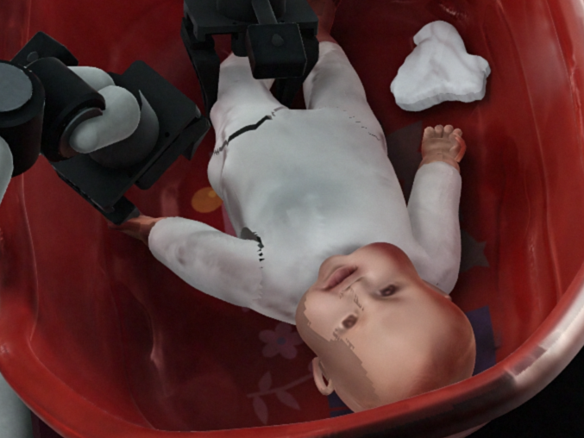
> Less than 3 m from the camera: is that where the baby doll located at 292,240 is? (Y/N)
Y.
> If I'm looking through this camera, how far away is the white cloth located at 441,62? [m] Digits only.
2.08
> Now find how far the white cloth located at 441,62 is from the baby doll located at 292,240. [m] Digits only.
0.29
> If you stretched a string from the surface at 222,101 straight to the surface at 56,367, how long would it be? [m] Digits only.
0.31
